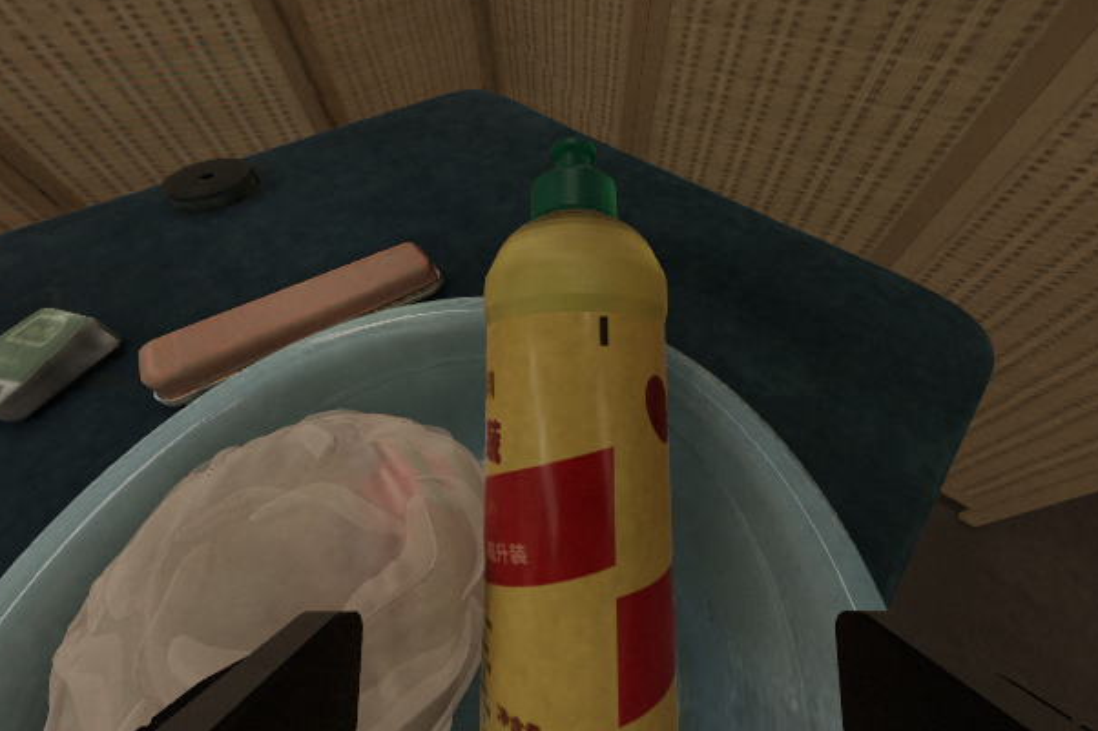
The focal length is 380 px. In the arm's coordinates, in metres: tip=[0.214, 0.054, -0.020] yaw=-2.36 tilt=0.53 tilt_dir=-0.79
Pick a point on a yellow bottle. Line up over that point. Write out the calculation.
Yellow bottle: pixel (611, 662)
Where the gripper would land: (586, 662)
Error right in the picture ≈ 0.007 m
Error up in the picture ≈ 0.000 m
Picture right, in the arm's axes = (cos(yaw), sin(yaw)) = (cos(-2.36), sin(-2.36)) = (-0.710, -0.704)
Picture up, in the arm's axes = (-sin(yaw), cos(yaw)) = (0.704, -0.710)
Move = error right × picture right + error up × picture up = 0.007 × (-0.710, -0.704) + 0.000 × (0.704, -0.710) = (-0.005, -0.005) m
Goal = tip + move = (0.214, 0.054) + (-0.005, -0.005) = (0.209, 0.049) m
Length of the move = √((-0.005)² + (-0.005)²) = 0.007 m
Already lined up (within 0.02 m)? 0.007 < 0.02, so yes
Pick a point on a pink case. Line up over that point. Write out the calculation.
Pink case: pixel (228, 332)
Where the gripper would land: (586, 662)
Error right in the picture ≈ -0.233 m
Error up in the picture ≈ 0.171 m
Picture right, in the arm's axes = (cos(yaw), sin(yaw)) = (cos(-2.36), sin(-2.36)) = (-0.710, -0.704)
Picture up, in the arm's axes = (-sin(yaw), cos(yaw)) = (0.704, -0.710)
Move = error right × picture right + error up × picture up = -0.233 × (-0.710, -0.704) + 0.171 × (0.704, -0.710) = (0.286, 0.043) m
Goal = tip + move = (0.214, 0.054) + (0.286, 0.043) = (0.500, 0.097) m
Length of the move = √(0.286² + 0.043²) = 0.289 m
Already lined up (within 0.02 m)? 0.289 ≥ 0.02, so no
